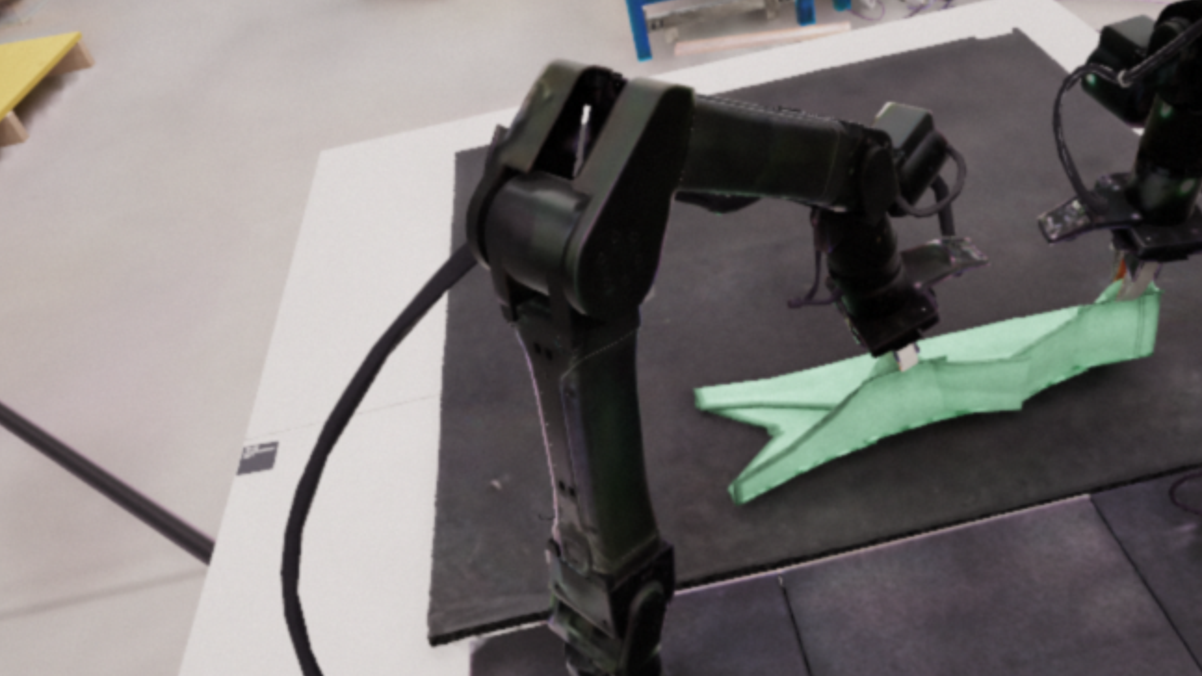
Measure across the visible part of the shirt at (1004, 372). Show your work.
Actual size ≈ 38.4 cm
Edges: (769, 433), (1155, 334)
Size in pixels = √((1155 - 769)² + (433 - 334)²) = 398 px
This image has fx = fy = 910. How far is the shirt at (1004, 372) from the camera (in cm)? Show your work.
Depth = focal length × actual size / size in pixels = 910 × 38.4 / 398 = 87.8 cm
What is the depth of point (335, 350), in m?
1.208
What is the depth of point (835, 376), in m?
0.987
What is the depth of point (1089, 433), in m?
0.885
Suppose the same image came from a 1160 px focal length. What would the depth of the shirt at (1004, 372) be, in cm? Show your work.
Depth = focal length × actual size / size in pixels = 1160 × 38.4 / 398 = 111.9 cm
